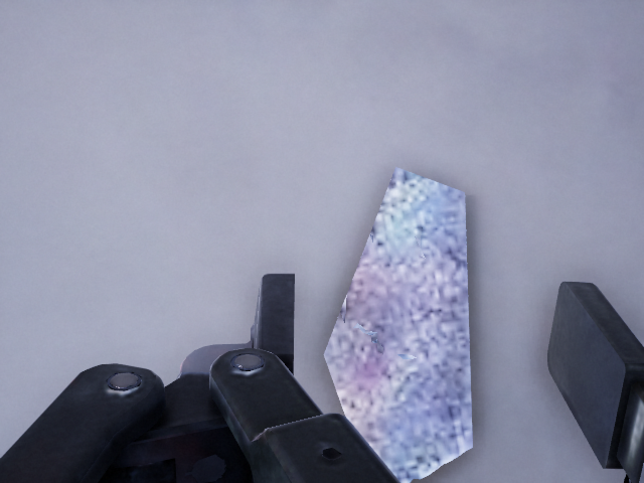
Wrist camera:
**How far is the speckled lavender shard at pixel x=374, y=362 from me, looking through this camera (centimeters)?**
17.1

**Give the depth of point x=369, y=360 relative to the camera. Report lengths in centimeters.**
17.2

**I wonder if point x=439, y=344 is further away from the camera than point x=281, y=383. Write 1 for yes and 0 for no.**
1

